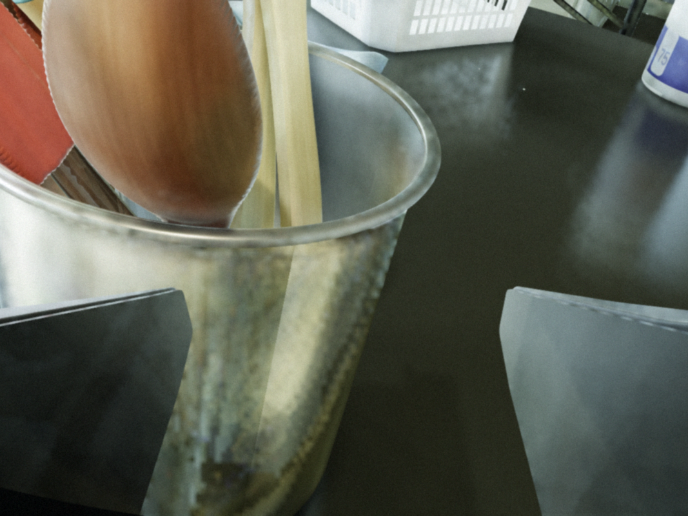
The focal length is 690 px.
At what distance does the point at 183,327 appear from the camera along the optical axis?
0.412 feet

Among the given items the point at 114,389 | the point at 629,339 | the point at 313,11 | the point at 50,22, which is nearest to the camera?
the point at 629,339

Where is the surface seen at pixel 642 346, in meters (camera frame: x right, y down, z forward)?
(0.029, 0.009, 0.066)

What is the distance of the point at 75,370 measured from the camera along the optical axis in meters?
0.083

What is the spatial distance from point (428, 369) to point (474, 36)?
0.546 m

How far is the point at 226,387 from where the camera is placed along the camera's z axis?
201 millimetres

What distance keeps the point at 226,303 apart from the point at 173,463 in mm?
71

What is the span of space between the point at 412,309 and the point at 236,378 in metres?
0.214

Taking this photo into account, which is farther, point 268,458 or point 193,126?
point 268,458

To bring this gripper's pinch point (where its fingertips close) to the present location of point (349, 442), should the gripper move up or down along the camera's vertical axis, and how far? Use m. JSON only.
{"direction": "down", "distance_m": 0.075}

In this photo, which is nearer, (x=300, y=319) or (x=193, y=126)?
(x=193, y=126)

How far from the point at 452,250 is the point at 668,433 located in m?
0.398

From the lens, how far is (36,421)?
7.4 cm

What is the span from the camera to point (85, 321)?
8.5 cm

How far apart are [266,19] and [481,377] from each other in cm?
21.5

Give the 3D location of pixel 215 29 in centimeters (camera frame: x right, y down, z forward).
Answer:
(-2.3, -4.0, 12.3)

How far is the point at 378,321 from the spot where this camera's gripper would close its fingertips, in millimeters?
262

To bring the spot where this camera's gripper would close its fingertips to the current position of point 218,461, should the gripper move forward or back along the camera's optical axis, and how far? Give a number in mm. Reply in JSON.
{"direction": "forward", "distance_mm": 96}

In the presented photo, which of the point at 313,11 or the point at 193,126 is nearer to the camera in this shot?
the point at 193,126

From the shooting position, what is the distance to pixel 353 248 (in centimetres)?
18.9

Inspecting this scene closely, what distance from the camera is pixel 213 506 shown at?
0.240 metres

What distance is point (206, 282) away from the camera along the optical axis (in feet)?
0.572

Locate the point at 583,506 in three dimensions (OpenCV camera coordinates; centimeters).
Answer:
(3.0, 3.1, 8.5)

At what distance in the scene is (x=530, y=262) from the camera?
461 millimetres

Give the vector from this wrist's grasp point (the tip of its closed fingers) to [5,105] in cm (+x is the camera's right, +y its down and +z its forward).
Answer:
(-8.4, -4.7, 4.7)

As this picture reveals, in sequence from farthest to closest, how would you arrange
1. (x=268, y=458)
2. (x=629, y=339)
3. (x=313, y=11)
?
(x=313, y=11) → (x=268, y=458) → (x=629, y=339)
